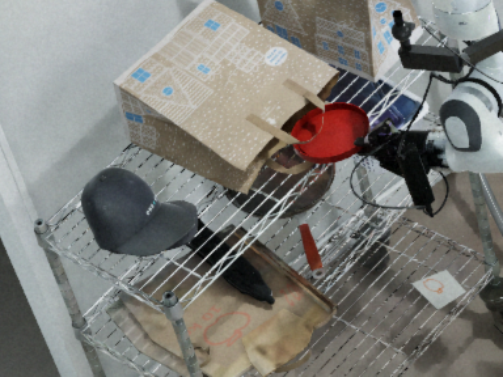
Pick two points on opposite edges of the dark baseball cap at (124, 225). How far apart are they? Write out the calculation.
Physical size ≈ 15.1 cm
Edges: (107, 249), (151, 189)
Size in pixels = sqrt((151 - 107)^2 + (249 - 189)^2) = 74 px
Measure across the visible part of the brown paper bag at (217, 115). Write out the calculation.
Physical size ≈ 33.8 cm
Edges: (188, 170), (264, 28)
Size in pixels = sqrt((264 - 188)^2 + (170 - 28)^2) = 161 px
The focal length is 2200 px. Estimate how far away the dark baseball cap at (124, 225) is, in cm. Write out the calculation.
Depth = focal length * physical size / size in pixels = 2200 * 15.1 / 74 = 448.9 cm
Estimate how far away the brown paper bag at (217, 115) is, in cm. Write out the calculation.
Depth = focal length * physical size / size in pixels = 2200 * 33.8 / 161 = 461.9 cm
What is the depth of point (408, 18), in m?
4.670
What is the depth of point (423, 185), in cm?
426.0
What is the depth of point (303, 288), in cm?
465.4
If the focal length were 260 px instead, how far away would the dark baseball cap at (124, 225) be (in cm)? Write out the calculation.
Depth = focal length * physical size / size in pixels = 260 * 15.1 / 74 = 53.1 cm
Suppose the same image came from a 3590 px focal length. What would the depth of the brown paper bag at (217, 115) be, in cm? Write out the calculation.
Depth = focal length * physical size / size in pixels = 3590 * 33.8 / 161 = 753.7 cm
